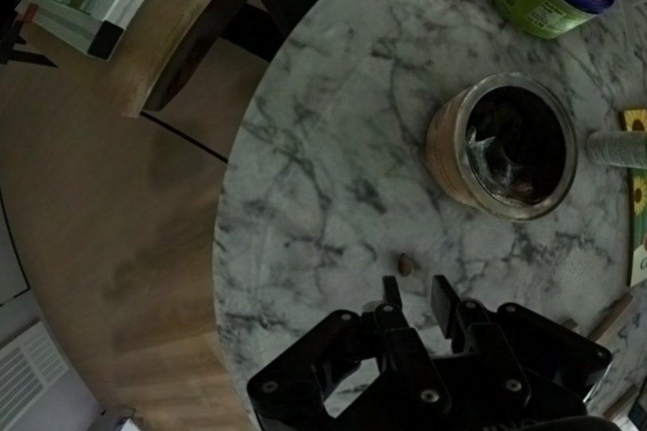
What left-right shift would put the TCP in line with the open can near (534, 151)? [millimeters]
right by 94 millimetres
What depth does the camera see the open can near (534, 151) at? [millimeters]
171 millimetres
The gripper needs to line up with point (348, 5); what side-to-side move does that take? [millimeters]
left by 39 millimetres
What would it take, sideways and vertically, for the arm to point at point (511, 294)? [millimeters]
right by 103 millimetres and down by 33 millimetres
